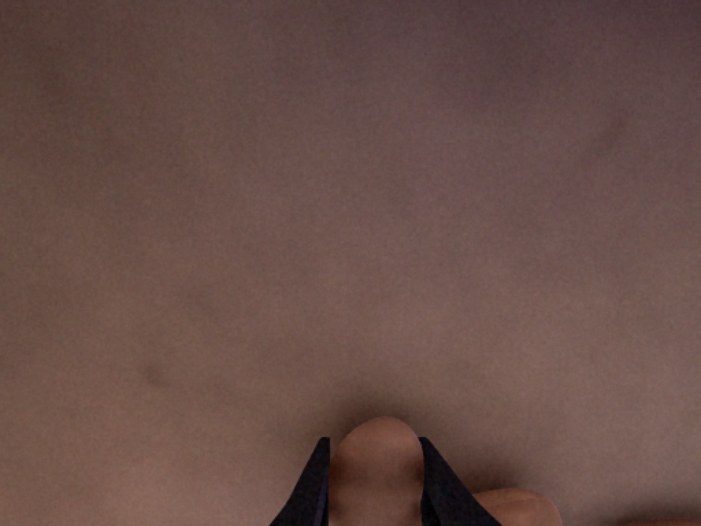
**Which has more distance from the camera: pixel [544, 504] or pixel [303, 482]?**
Pixel [544, 504].

**How far does pixel [526, 515] sit from pixel [303, 482]?**
Roughly 8 centimetres.

**quick q: pixel [541, 525] under 9 centimetres from the cam? Answer yes or no.**
No.

